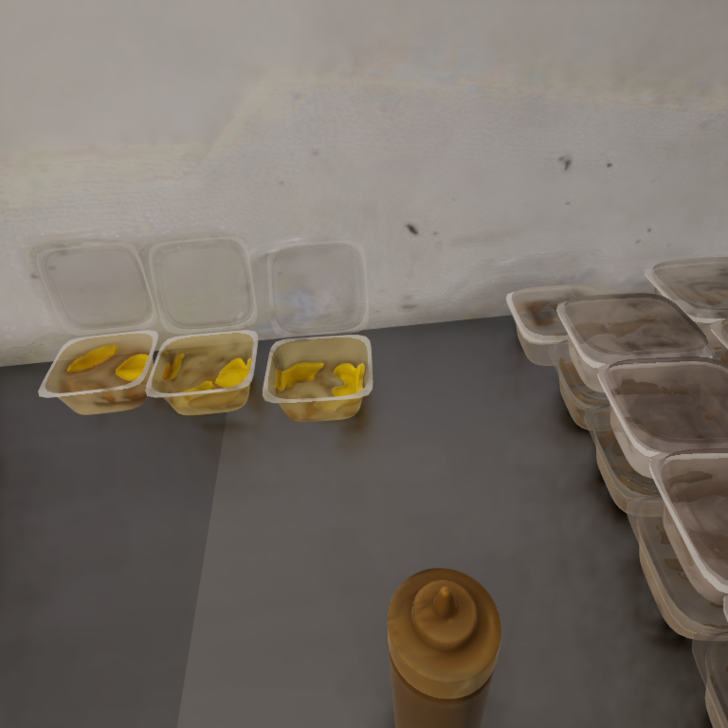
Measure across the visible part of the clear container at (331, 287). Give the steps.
True size ≈ 12.7 cm
Opposite edges: (269, 291), (367, 285)
Size in pixels = √((367 − 269)² + (291 − 285)²) = 98 px
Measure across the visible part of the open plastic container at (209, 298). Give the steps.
True size ≈ 12.6 cm
Opposite edges: (154, 291), (252, 279)
Size in pixels = √((252 − 154)² + (291 − 279)²) = 99 px
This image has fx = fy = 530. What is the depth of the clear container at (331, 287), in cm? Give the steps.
Depth = focal length × true size / size in pixels = 530 × 12.7 / 98 = 68.7 cm
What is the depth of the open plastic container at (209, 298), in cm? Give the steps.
Depth = focal length × true size / size in pixels = 530 × 12.6 / 99 = 67.5 cm
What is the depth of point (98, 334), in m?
0.74
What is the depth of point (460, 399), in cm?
64.2
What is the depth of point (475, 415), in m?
0.62
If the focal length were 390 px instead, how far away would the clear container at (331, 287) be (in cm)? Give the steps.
Depth = focal length × true size / size in pixels = 390 × 12.7 / 98 = 50.5 cm
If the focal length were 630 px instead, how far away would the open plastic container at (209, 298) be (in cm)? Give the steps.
Depth = focal length × true size / size in pixels = 630 × 12.6 / 99 = 80.2 cm
